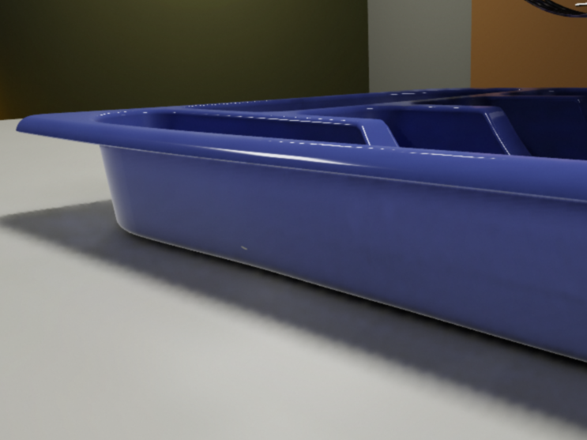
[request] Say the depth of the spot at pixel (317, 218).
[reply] about 22.1cm
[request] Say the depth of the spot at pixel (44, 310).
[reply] about 22.5cm
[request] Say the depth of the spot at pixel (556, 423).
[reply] about 14.0cm
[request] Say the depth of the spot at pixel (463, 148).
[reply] about 32.5cm
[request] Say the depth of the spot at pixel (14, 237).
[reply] about 32.7cm
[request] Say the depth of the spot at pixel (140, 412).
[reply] about 15.4cm
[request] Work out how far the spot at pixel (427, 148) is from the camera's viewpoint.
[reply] about 34.0cm
